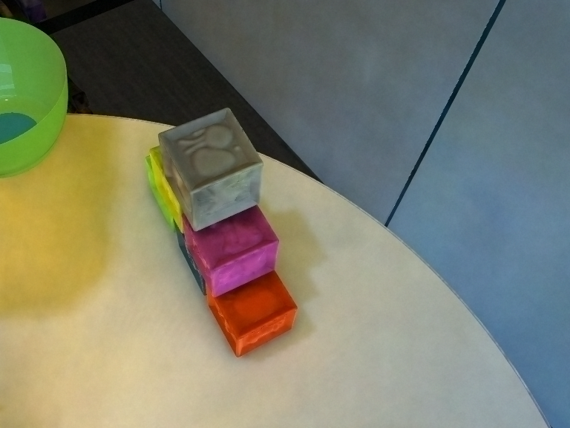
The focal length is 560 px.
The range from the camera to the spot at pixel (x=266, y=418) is 45 cm.
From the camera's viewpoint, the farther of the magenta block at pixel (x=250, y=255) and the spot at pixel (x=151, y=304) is the spot at pixel (x=151, y=304).
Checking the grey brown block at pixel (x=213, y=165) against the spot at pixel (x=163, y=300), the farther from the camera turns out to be the spot at pixel (x=163, y=300).
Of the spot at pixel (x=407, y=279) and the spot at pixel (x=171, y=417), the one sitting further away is the spot at pixel (x=407, y=279).
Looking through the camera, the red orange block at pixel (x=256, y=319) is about 44 cm away.
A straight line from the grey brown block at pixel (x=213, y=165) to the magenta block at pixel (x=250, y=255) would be 8 cm long.
